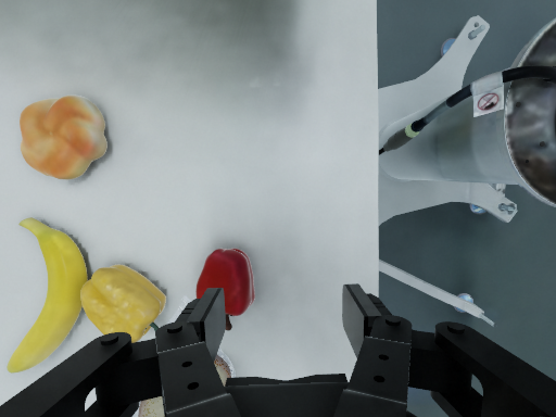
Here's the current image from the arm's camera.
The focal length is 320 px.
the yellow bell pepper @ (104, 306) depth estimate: 35.1 cm.
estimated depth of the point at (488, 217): 113.2 cm.
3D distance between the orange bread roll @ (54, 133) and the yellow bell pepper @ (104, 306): 19.3 cm.
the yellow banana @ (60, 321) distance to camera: 37.7 cm.
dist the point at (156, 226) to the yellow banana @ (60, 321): 15.6 cm.
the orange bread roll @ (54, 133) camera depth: 35.8 cm.
